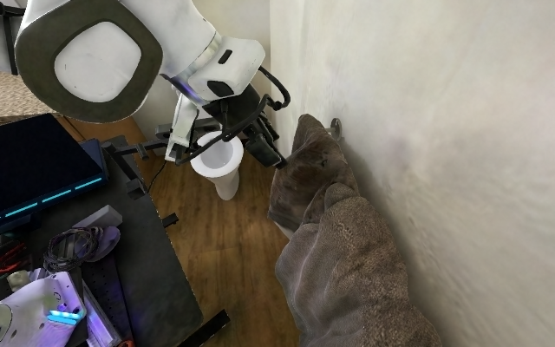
Distance of the coil located at 80,231 from the lens? Report lengths in centimeters. Tell me briefly.
I'd say 63.5 centimetres.
In this picture, how far from the camera is the spot at 302,277? Report lengths in centimeters. Tell me briefly.
Estimated at 47.7 centimetres.
Camera-to-grey brown towel located at 339,267 range? Report lengths in centimeters. Tell me briefly.
It's 30.9 centimetres away.
Give me the direct distance from the coil located at 80,231 to the spot at 268,338. Report lengths in centimeters. Tell me briefly.
They're about 103.3 centimetres apart.
what depth is the spot at 115,55 at
Report lengths in centimeters. Tell me briefly.
That's 18.1 centimetres.
What depth would a depth sensor at the camera report for the spot at 321,57? Report lengths in centimeters. Tell me briefly.
About 56.2 centimetres from the camera.
